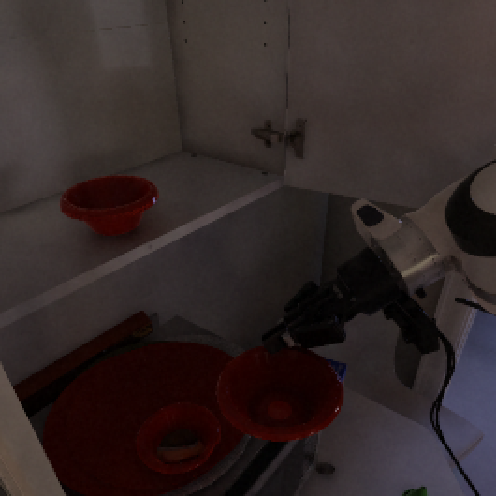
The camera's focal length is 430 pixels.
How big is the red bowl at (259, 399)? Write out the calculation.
Physical size ≈ 14.5 cm
Edge pixels: (217, 396), (342, 390)
Apparent size = √((342 - 217)² + (396 - 390)²) = 125 px
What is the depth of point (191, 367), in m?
0.971
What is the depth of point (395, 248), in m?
0.492
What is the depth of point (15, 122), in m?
0.728
